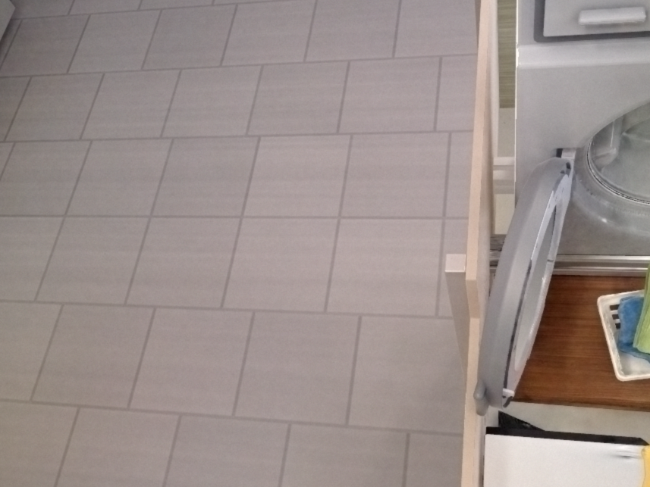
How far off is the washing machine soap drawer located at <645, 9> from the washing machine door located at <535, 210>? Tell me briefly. Approximately 0.17 m.
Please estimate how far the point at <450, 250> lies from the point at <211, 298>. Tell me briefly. ~0.69 m
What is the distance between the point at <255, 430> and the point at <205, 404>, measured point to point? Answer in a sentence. That's roughly 0.16 m.
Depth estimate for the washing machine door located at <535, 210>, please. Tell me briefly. About 0.58 m from the camera.
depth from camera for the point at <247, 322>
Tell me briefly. Around 1.97 m.
